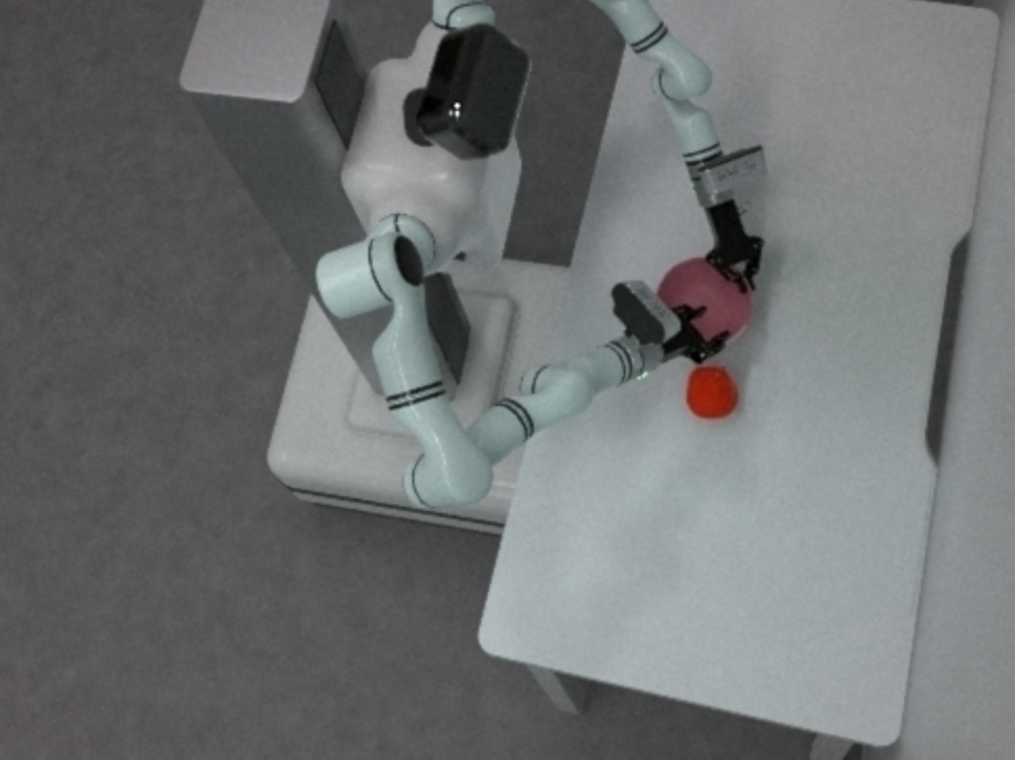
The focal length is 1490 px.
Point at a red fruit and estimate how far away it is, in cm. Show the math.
Pixel: (708, 394)
Endpoints: (686, 393), (738, 393)
Span in pixels = 738 - 686 = 52 px
Real span ≈ 7.7 cm
Distance from the camera = focal length * real span / span in pixels = 1490 * 7.7 / 52 = 220.6 cm
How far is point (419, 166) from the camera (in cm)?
187.1
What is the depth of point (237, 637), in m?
2.957
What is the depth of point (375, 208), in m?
1.869
